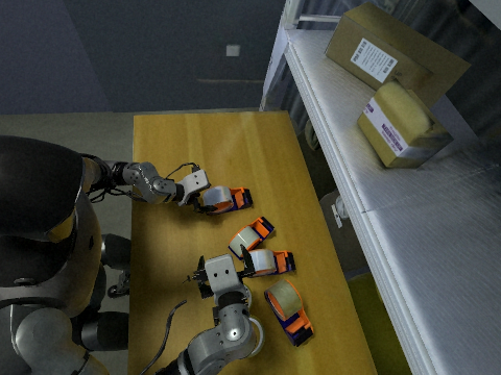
I'm about to grab the small brown carton @ <411, 146>. How wide is it, in inches? Just the number.
Answer:
8.0
Now find how far the white roll @ <209, 195> is from the brown carton @ <387, 51>. (Unit: inches) Just the number.
Answer:
25.6
